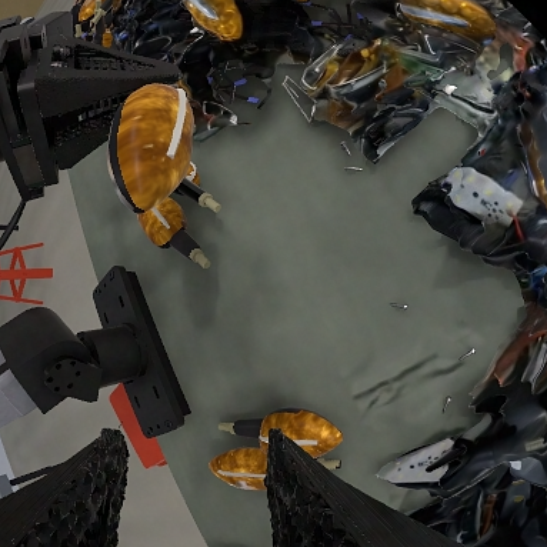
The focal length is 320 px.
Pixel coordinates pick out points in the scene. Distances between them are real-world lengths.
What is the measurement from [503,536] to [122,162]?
320mm

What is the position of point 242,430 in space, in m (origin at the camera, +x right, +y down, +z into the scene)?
(-0.025, 0.138, 0.256)

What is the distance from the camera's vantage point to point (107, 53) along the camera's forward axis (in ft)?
0.438

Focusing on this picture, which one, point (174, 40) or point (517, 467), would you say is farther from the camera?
point (174, 40)

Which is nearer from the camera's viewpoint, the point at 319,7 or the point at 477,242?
the point at 477,242

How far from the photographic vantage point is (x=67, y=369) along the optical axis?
0.685 feet

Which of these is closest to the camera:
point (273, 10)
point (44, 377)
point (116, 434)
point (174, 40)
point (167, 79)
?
point (116, 434)

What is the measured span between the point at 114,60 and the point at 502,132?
0.815 feet

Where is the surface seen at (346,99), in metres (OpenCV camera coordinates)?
(0.060, -0.137, 0.223)

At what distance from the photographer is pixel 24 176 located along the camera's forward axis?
0.431 ft

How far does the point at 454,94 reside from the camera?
0.196 metres

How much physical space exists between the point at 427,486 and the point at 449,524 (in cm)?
6.7

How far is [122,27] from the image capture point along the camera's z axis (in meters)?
0.270

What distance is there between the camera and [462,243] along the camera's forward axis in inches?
7.12

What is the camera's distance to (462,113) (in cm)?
19.7

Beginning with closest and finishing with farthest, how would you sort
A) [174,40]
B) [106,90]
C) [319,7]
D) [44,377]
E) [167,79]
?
[106,90] < [167,79] < [44,377] < [319,7] < [174,40]

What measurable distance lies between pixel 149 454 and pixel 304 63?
0.935 metres

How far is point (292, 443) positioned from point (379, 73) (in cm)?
26.2

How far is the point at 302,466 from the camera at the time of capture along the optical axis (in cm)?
6.2

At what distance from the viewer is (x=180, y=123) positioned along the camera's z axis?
0.120 metres

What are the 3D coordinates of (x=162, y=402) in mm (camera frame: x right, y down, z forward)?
(-114, 131, 293)

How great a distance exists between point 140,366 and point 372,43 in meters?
0.377

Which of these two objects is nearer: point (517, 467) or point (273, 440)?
point (273, 440)
